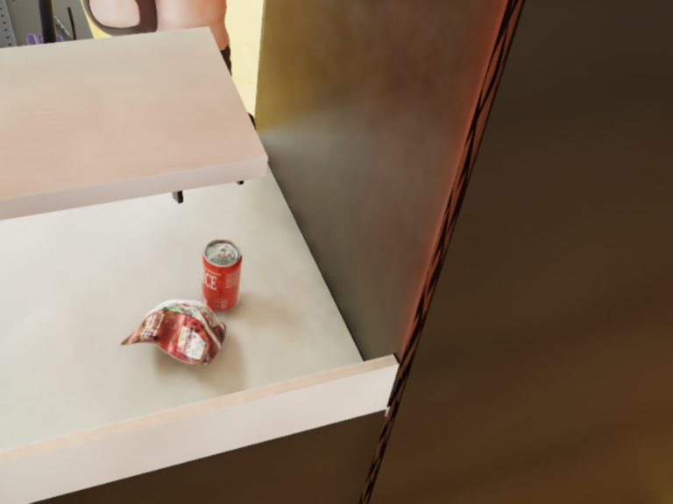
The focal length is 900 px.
more distant of the surface at (490, 78) / the juice can seen at (227, 294)	the juice can seen at (227, 294)
nearest to cam (the surface at (389, 183)|the surface at (134, 38))	the surface at (134, 38)
depth at the surface at (348, 211)	126 centimetres
which nearer the surface at (437, 48) or the surface at (100, 374)	the surface at (437, 48)
the surface at (523, 411) observed depth	143 centimetres
line length the juice can seen at (227, 294) to the surface at (389, 183)	33 centimetres
